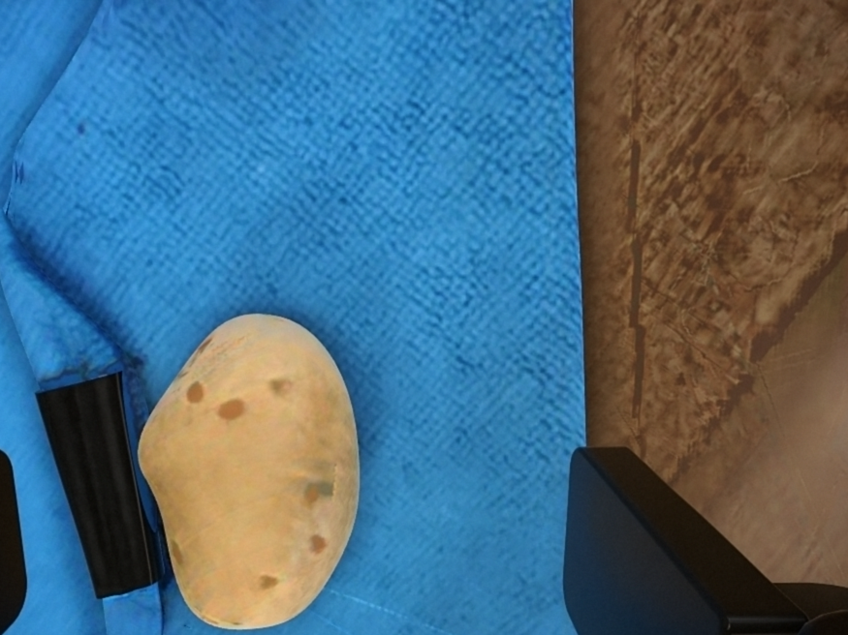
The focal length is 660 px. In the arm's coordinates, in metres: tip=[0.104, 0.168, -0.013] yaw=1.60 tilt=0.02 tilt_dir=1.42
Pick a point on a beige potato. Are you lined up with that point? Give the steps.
Beige potato: at (274, 526)
Spot straight below the gripper: (315, 432)
Offset right in the image ≈ -0.007 m
Offset up in the image ≈ -0.015 m
Image right, in the arm's axes = (cos(yaw), sin(yaw)) = (cos(1.60), sin(1.60)) = (-0.029, 1.000)
Image up, in the arm's axes = (-sin(yaw), cos(yaw)) = (-1.000, -0.029)
Move = offset right * image right + offset up * image up = -0.007 * (-0.029, 1.000) + (-0.015) * (-1.000, -0.029) = (0.015, -0.007) m
Goal = tip + move = (0.104, 0.168) + (0.015, -0.007) = (0.119, 0.161) m
Distance to move = sqrt(0.015^2 + (-0.007)^2) = 0.017 m
Lined up (within 0.02 m)? 0.017 < 0.02, so yes
